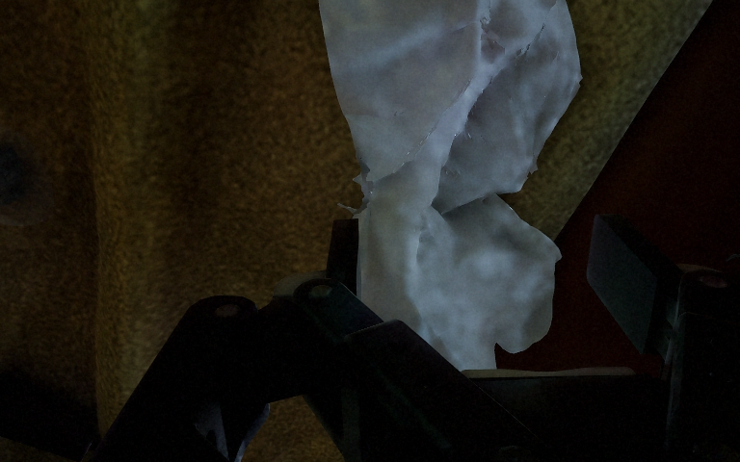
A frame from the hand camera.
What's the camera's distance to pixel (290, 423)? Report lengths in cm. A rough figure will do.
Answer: Approximately 29cm.
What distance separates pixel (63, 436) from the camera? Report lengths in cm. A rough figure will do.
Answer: Approximately 26cm.
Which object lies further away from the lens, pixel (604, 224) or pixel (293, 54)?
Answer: Pixel (293, 54).
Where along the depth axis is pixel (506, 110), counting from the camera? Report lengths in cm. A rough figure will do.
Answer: Approximately 19cm.
